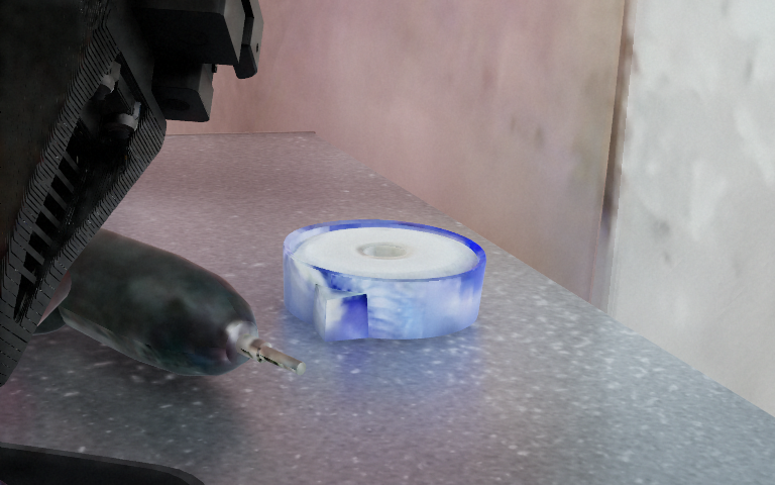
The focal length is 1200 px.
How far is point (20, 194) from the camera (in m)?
0.232
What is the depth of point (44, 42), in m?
0.230
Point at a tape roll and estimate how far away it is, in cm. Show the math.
Location: (388, 261)
Endpoints: (283, 281), (484, 276)
Size in the image = √((484 − 283)² + (281 − 276)²) = 201 px
True size ≈ 8.9 cm
Distance = focal length × true size ÷ size in the image = 1200 × 8.9 ÷ 201 = 53.1 cm
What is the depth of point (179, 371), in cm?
44.6
